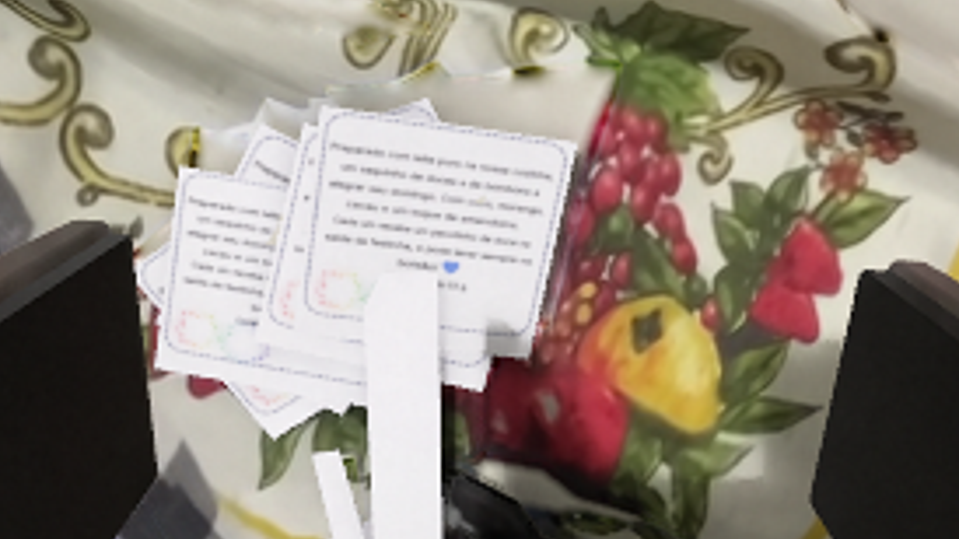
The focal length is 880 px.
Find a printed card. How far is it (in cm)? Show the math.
Location: (369, 173)
Opposite edges: (308, 219), (552, 254)
Span in pixels = √((552 - 308)² + (254 - 219)²) = 246 px
Physical span ≈ 6.2 cm
Distance = focal length × physical span / span in pixels = 880 × 6.2 / 246 = 22.2 cm
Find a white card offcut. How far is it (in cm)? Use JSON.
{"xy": [348, 537], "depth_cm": 24.9}
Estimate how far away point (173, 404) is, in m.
0.24
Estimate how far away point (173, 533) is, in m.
0.24
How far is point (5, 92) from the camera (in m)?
0.23
